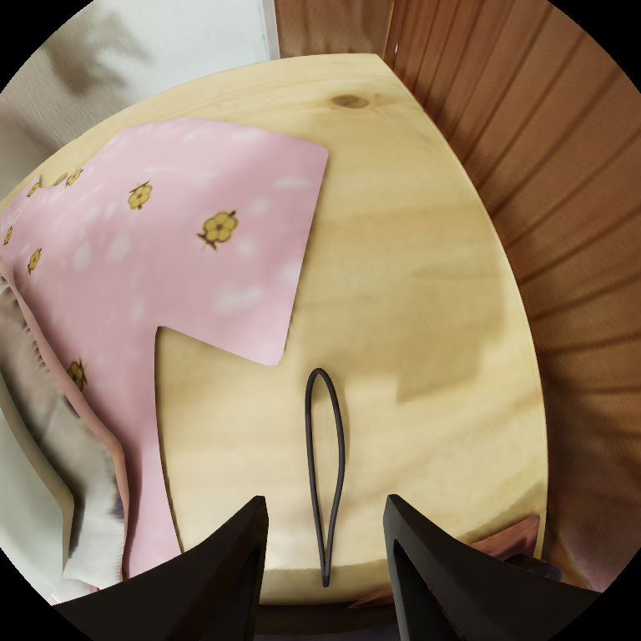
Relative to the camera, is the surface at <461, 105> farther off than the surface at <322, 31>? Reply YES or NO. NO
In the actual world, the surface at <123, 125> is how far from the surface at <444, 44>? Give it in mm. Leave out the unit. 288
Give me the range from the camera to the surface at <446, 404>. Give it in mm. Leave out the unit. 117
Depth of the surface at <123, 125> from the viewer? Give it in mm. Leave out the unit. 164
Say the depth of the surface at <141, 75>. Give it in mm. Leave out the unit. 207
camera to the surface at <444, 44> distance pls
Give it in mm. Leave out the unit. 109
